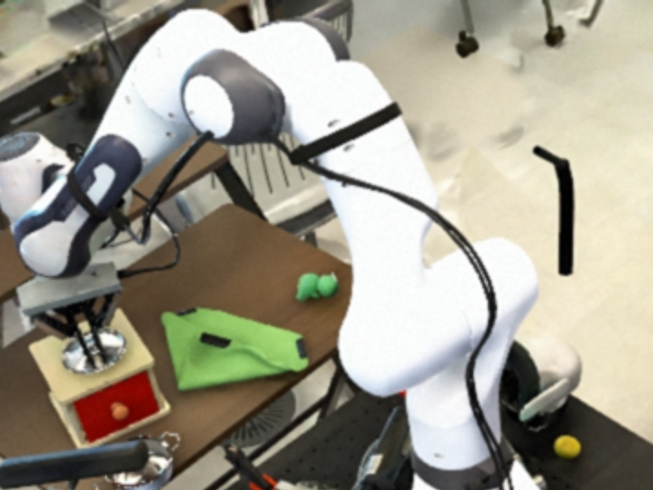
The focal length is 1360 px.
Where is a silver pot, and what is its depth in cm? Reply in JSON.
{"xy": [151, 481], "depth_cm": 192.7}
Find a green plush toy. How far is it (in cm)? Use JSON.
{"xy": [305, 284], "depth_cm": 222.7}
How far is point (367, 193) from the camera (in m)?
1.460
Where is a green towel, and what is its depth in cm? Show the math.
Pixel: (225, 354)
Opposite edges: (170, 352), (292, 332)
Span in pixels = √((292 − 170)² + (352 − 332)²) = 124 px
Real span ≈ 19.5 cm
Distance from the camera = focal length × real span ÷ span in pixels = 1360 × 19.5 ÷ 124 = 213.9 cm
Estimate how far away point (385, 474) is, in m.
1.823
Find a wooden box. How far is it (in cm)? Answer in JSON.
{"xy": [135, 403], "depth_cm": 202.9}
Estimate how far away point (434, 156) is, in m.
3.745
